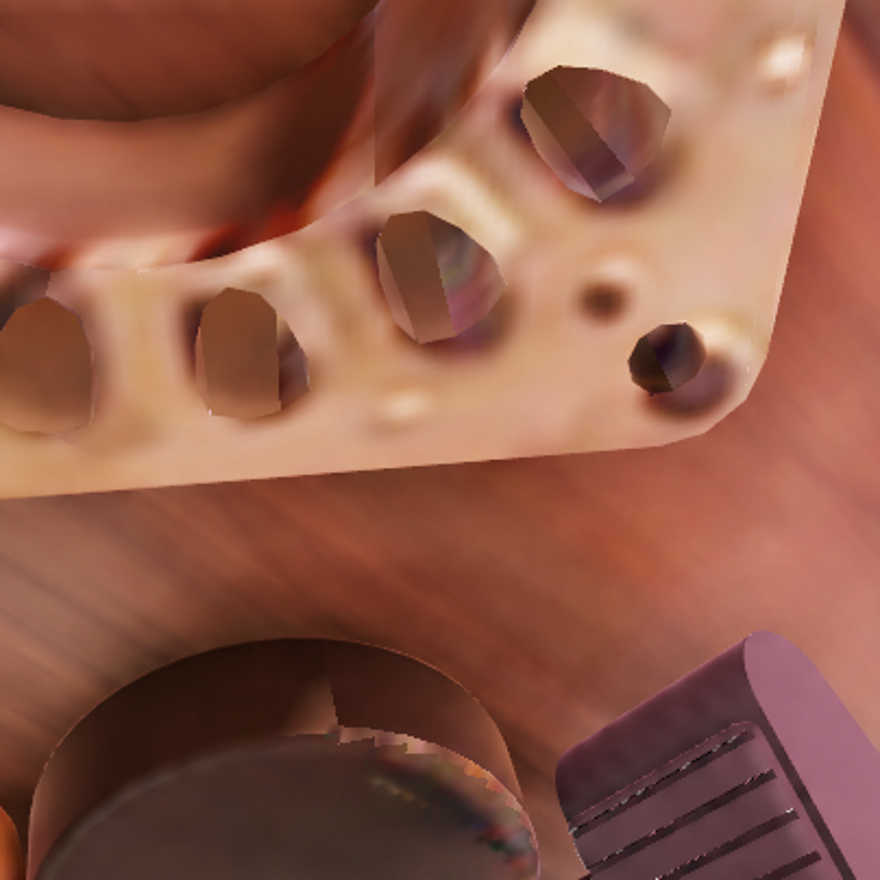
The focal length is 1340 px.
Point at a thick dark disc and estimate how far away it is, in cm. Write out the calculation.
Pixel: (330, 785)
Edge pixels: (28, 840), (535, 840)
Span in pixels = 535 − 28 = 507 px
True span ≈ 4.4 cm
Depth = focal length × true span ÷ span in pixels = 1340 × 4.4 ÷ 507 = 11.6 cm
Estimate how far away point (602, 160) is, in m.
0.08
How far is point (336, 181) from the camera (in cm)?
7.4
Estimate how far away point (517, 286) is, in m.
0.08
